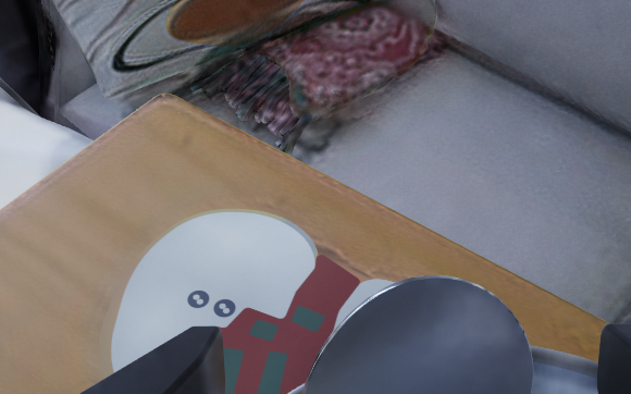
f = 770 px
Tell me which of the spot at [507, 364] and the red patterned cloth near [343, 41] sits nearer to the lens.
The spot at [507, 364].

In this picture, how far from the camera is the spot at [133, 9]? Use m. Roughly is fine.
1.07 metres.

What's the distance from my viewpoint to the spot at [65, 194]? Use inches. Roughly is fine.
12 inches.

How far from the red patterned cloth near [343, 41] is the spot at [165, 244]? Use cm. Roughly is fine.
94 centimetres.

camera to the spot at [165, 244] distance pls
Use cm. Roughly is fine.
29 centimetres.

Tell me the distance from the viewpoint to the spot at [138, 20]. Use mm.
1074 millimetres.

